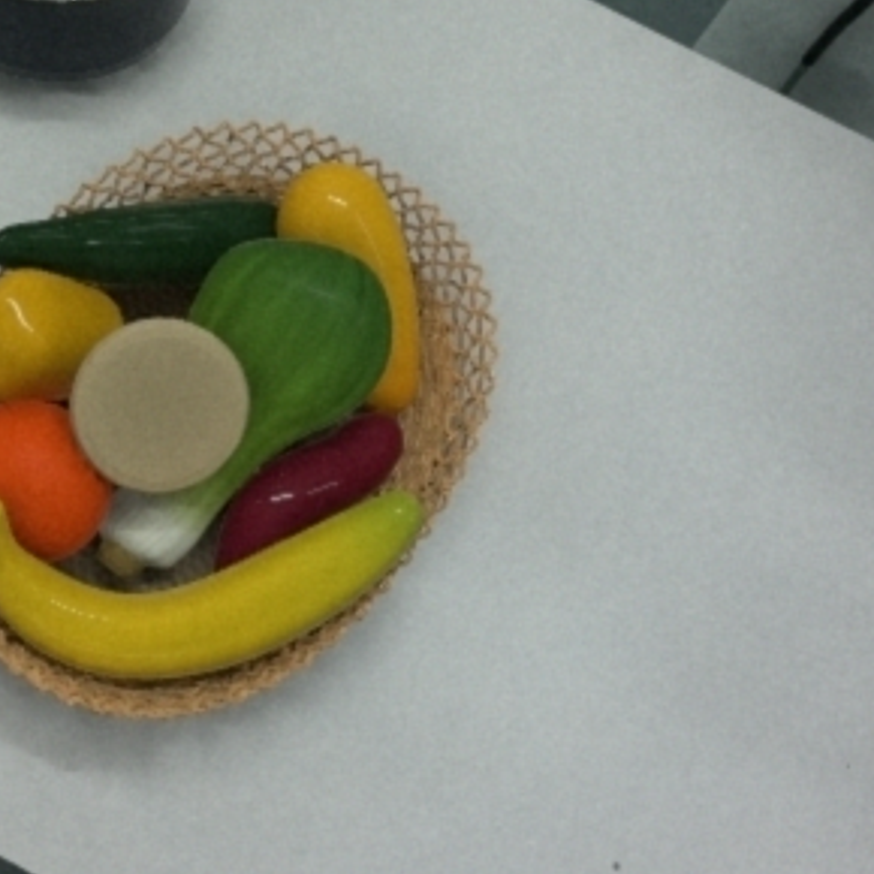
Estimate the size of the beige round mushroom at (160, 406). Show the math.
Real size ~ 7.9 cm
Endpoints: (70, 406), (250, 406)
Size in the image = 250 - 70 = 180 px
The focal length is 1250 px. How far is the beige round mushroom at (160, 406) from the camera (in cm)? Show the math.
Distance from the camera = focal length * real size / size in the image = 1250 * 7.9 / 180 = 54.9 cm
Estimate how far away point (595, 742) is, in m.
0.61
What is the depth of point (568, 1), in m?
0.78
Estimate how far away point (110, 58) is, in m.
0.68
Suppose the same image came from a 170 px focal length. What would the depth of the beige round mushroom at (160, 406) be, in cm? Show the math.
Distance from the camera = focal length * real size / size in the image = 170 * 7.9 / 180 = 7.5 cm
